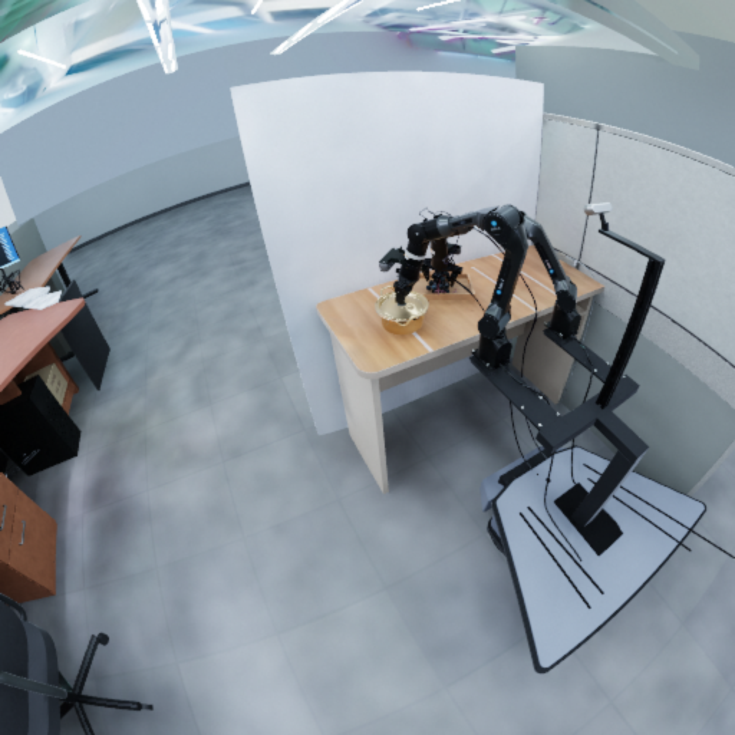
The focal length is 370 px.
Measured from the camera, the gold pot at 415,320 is 1.1 m away.
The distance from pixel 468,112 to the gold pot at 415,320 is 0.8 m.
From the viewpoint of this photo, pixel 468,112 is 1.1 m away.
